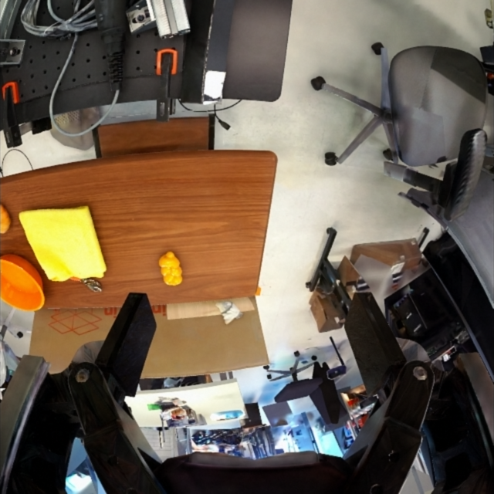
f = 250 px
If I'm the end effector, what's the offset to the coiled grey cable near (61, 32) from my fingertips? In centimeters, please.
24.7 to the left, 23.0 up, 21.0 forward
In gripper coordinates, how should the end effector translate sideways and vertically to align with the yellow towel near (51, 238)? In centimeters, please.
35.9 to the left, 9.5 down
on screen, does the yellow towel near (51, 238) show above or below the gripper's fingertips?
above
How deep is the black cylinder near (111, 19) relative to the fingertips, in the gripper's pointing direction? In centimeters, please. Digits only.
21.1
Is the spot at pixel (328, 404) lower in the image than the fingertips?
yes
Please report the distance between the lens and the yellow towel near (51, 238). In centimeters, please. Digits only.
36.3
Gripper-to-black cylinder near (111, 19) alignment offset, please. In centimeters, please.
16.6 to the left, 21.9 up
